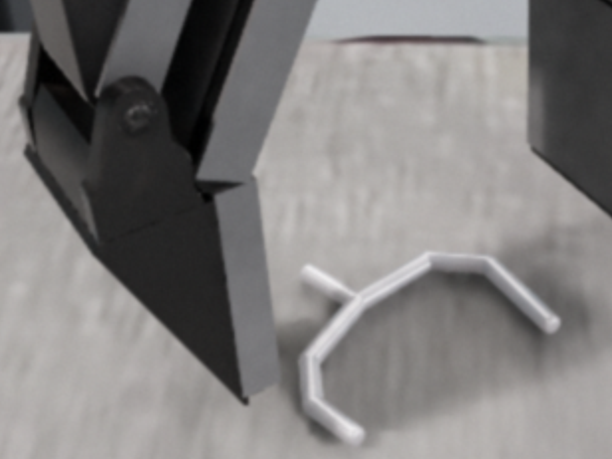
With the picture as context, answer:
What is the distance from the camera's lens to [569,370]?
236mm

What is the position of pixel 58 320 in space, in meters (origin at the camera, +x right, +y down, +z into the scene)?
(-0.041, 0.015, 0.253)

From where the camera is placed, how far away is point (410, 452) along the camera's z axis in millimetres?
225

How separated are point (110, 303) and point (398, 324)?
0.048 meters

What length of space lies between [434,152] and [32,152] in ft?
0.323

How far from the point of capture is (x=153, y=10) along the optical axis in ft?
0.586

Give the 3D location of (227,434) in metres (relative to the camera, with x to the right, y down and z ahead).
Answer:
(-0.012, 0.031, 0.231)

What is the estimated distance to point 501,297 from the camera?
25.0cm

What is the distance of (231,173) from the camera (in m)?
0.192

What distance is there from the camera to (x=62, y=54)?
18.4 centimetres

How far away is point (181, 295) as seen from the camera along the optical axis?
0.656ft

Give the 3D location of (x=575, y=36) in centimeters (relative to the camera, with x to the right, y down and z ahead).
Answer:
(4.0, -2.9, 23.1)

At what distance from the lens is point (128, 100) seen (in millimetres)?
179

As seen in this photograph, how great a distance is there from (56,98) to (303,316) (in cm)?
7.0

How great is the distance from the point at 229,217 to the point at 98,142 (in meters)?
0.022

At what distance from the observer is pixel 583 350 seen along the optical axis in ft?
0.785
